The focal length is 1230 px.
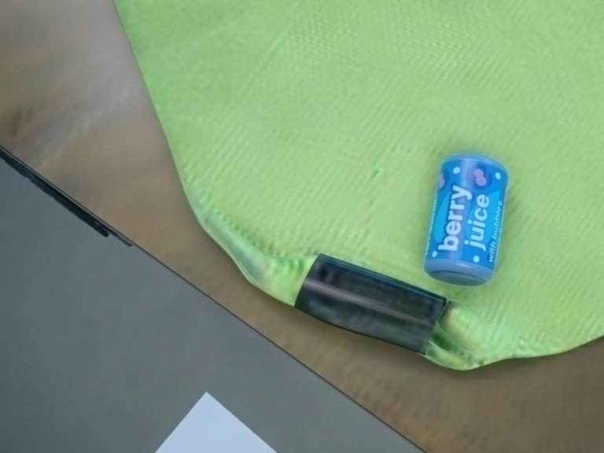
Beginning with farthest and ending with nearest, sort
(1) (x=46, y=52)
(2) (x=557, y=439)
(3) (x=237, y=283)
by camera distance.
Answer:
1. (1) (x=46, y=52)
2. (3) (x=237, y=283)
3. (2) (x=557, y=439)

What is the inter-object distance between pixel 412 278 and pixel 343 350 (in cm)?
3.1

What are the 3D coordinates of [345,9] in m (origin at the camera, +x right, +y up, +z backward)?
(0.015, 0.073, -0.411)

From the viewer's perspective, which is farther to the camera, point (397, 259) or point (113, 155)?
point (113, 155)

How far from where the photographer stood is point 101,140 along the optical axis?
1.356 ft

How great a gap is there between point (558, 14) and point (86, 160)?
16.3 centimetres

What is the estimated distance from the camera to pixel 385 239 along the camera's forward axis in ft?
1.27

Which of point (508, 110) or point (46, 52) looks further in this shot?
point (46, 52)

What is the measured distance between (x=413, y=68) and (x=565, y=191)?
6.4cm

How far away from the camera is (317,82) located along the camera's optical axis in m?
0.41

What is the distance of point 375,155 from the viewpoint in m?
0.40

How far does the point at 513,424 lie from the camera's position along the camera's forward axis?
0.37 m

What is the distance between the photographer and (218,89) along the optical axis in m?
0.41

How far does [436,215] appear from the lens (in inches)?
14.57

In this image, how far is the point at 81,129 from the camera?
41.5 centimetres

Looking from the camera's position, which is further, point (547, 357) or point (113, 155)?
point (113, 155)

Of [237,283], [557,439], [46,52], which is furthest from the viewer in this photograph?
[46,52]

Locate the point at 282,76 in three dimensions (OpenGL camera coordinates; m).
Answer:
(-0.006, 0.050, -0.408)

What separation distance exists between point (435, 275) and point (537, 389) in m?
0.05

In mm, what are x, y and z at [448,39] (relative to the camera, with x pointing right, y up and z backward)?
(48, 61, -403)

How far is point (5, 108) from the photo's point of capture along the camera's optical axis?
42.2cm

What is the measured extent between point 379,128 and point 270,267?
5.9 cm

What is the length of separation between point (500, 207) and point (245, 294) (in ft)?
0.28
